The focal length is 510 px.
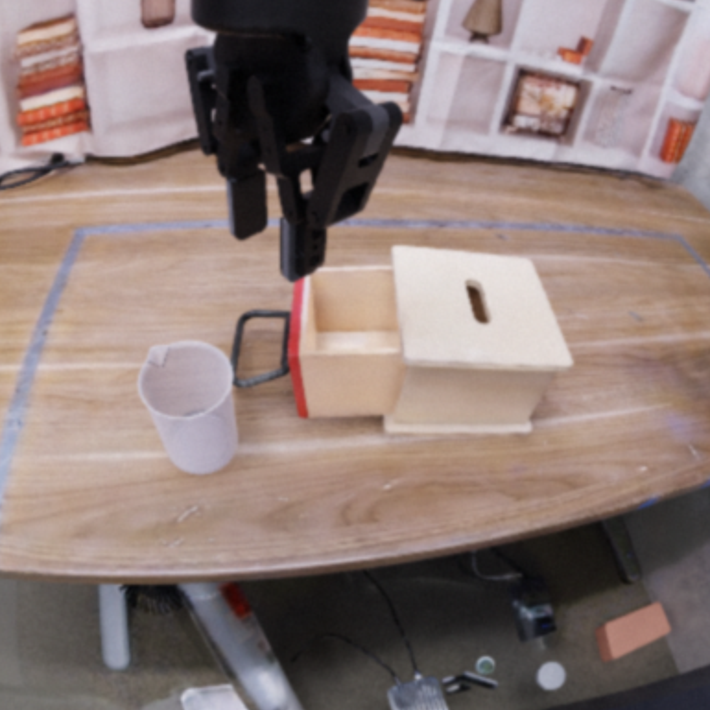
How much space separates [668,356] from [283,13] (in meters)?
0.640

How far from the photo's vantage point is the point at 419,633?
3.656ft

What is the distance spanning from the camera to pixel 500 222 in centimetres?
75.5

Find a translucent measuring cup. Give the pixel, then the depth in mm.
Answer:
[203,397], 449 mm

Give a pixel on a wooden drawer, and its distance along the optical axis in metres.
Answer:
(319, 331), 0.546 metres

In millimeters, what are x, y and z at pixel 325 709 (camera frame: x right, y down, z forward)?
(-98, 809, 973)

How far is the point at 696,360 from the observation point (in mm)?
590

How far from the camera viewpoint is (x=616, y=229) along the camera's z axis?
0.800 metres

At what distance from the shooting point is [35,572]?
1.124 feet

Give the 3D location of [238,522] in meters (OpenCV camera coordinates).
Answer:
(-0.099, 0.139, 0.401)

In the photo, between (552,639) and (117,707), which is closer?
(117,707)

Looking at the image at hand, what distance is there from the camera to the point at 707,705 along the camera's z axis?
39.1 cm

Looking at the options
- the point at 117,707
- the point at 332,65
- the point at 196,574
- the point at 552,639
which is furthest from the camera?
the point at 552,639

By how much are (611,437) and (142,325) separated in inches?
20.70

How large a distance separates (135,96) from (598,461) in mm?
805

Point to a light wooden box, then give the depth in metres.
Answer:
(467, 338), 0.413 metres

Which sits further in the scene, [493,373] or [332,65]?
[493,373]

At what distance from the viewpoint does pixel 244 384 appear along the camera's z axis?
0.450m

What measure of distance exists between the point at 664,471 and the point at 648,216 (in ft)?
2.025

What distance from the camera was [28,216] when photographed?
2.113ft
